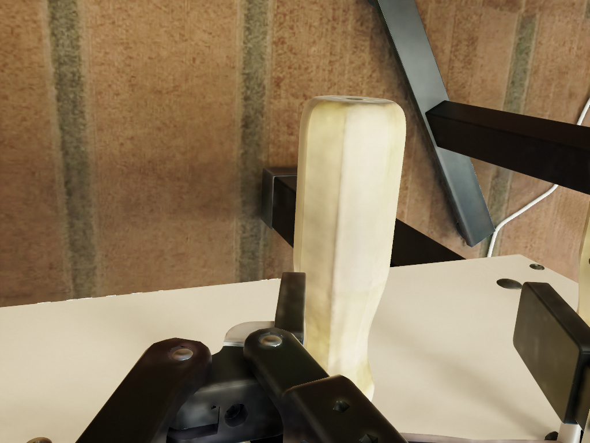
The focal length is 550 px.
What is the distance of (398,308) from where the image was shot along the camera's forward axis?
1.483 ft

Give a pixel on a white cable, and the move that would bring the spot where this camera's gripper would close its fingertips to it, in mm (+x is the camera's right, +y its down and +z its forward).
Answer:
(490, 250), offset (431, 45, 1137)

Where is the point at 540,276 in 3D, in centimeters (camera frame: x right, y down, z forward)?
(24.0, 5.4, 53.3)

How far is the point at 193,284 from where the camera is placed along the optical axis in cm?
107.4

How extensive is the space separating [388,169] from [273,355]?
90mm

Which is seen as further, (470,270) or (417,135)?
(417,135)

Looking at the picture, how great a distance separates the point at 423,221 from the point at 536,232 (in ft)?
1.11

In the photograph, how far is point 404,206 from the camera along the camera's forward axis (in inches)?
46.89

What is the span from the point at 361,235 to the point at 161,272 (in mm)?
905

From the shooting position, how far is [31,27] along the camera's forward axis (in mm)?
845

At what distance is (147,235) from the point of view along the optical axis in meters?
1.01

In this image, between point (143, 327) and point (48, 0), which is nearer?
point (143, 327)

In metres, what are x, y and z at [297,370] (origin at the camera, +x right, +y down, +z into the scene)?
(0.001, 0.029, 0.107)

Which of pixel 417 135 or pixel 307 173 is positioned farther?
pixel 417 135

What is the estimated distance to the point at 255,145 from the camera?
1030mm

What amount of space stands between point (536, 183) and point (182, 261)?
2.770ft

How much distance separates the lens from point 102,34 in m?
0.88

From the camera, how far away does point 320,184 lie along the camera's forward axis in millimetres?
184
